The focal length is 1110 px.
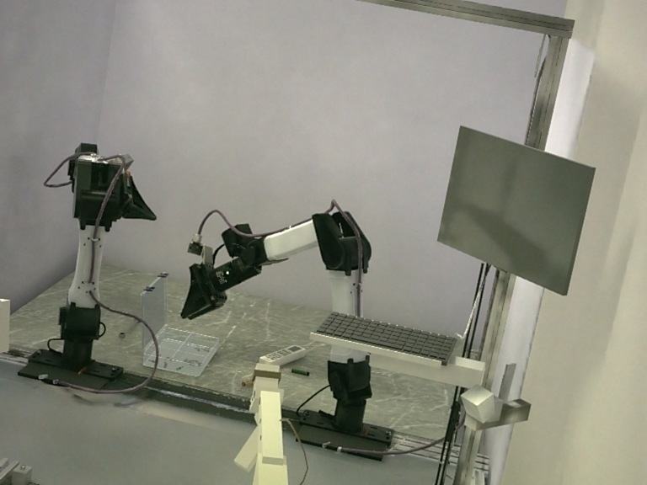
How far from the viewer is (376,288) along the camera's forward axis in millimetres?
3073

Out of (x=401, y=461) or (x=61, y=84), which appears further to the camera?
(x=61, y=84)

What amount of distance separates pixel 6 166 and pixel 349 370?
0.94m

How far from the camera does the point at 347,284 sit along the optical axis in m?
2.28

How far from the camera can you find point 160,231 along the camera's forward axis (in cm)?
313.6

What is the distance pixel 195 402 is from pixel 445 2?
3.325 feet

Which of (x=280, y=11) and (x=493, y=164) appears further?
(x=280, y=11)

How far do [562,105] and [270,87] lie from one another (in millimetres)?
956

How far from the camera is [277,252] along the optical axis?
241.8cm

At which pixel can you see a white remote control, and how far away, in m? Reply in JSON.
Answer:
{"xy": [293, 353], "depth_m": 2.685}

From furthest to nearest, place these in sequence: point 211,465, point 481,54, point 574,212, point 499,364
point 481,54 → point 499,364 → point 211,465 → point 574,212

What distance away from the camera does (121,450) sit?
2.10 meters

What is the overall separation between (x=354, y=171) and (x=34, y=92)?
87.7 centimetres

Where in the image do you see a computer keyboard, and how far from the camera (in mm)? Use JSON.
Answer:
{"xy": [377, 333], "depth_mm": 1934}

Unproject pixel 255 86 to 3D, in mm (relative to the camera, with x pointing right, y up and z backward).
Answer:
(-184, 424, -3001)

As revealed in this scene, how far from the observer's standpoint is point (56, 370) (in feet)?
7.81

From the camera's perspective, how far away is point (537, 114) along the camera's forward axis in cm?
186.1

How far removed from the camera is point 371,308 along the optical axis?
3088mm

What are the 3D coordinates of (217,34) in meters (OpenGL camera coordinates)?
(-0.286, 0.563, -2.986)

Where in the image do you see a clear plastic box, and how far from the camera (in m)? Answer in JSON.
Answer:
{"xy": [181, 349], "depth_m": 2.579}
